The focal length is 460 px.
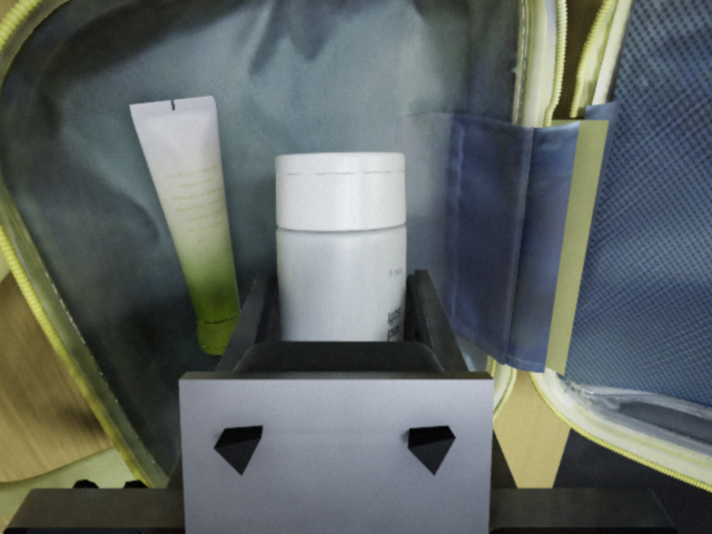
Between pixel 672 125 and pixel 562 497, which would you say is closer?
pixel 562 497

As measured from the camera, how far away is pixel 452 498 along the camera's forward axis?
0.04 meters

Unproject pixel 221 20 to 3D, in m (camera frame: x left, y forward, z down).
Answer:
(0.056, 0.190, -0.103)

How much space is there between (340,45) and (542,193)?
0.400ft

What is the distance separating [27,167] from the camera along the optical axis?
0.519 ft

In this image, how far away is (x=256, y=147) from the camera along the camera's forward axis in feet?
0.73

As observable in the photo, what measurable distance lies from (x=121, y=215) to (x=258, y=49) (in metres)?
0.10

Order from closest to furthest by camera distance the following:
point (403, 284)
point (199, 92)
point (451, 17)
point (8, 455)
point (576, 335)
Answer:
1. point (403, 284)
2. point (199, 92)
3. point (451, 17)
4. point (8, 455)
5. point (576, 335)

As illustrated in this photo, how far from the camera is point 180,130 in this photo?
0.20 metres

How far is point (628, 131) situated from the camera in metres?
0.23

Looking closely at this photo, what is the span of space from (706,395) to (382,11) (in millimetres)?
308

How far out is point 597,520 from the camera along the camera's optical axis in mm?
66

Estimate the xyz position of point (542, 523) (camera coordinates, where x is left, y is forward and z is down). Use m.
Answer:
(-0.026, 0.066, 0.037)

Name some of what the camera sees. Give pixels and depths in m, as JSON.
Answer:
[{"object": "green-white tube", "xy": [184, 129], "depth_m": 0.198}]

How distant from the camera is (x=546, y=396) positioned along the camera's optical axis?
32.7cm

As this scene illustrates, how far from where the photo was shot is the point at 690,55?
0.21 meters

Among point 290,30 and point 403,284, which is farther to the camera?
point 290,30

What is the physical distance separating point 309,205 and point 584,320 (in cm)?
25.2
